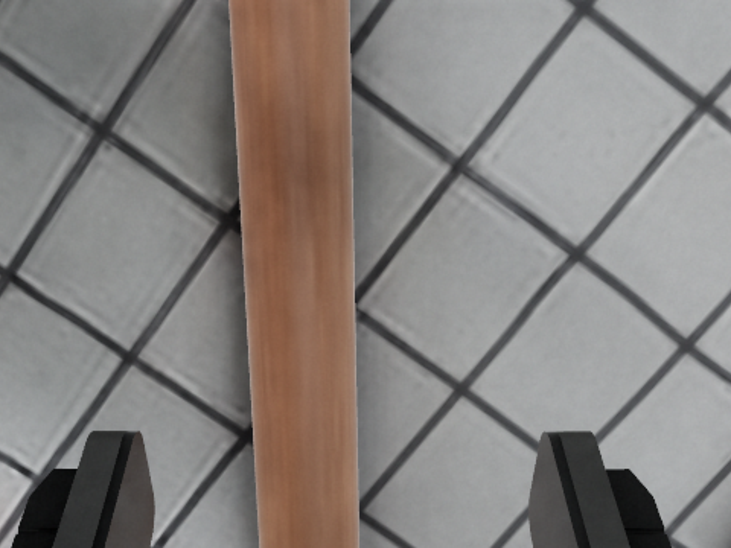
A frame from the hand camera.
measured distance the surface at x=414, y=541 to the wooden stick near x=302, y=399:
6.9 centimeters.
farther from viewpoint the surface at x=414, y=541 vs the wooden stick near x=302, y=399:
The surface at x=414, y=541.
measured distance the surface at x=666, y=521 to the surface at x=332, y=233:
13.1 centimeters.
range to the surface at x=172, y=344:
24.2 centimeters.
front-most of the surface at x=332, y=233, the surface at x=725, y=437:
The surface at x=332, y=233.
